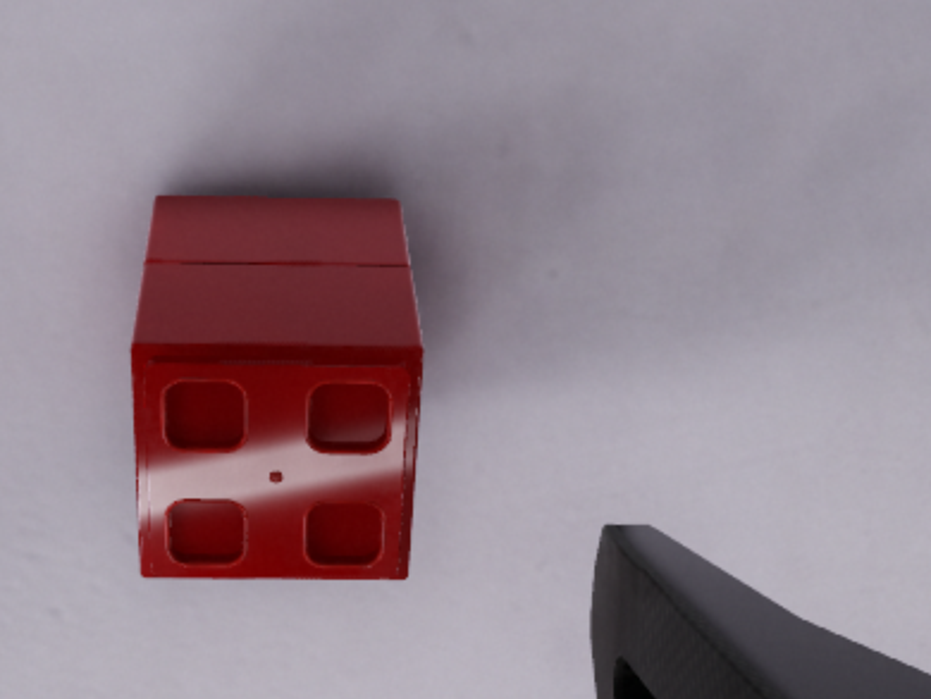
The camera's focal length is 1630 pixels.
closer object to fingertips the red toy building brick at pixel (278, 421) vs the red toy brick at pixel (223, 237)	red toy building brick
